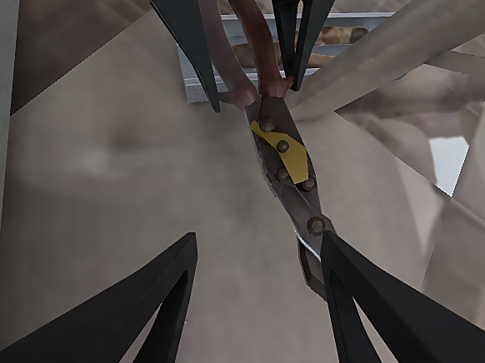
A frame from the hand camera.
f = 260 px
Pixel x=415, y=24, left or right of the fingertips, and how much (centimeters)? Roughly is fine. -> For pixel x=415, y=24: 9 centimeters right.
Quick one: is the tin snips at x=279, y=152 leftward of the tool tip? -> nope
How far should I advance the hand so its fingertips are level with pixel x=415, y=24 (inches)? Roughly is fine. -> Pixel x=415, y=24: 4 inches.
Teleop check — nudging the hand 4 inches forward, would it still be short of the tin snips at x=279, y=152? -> nope
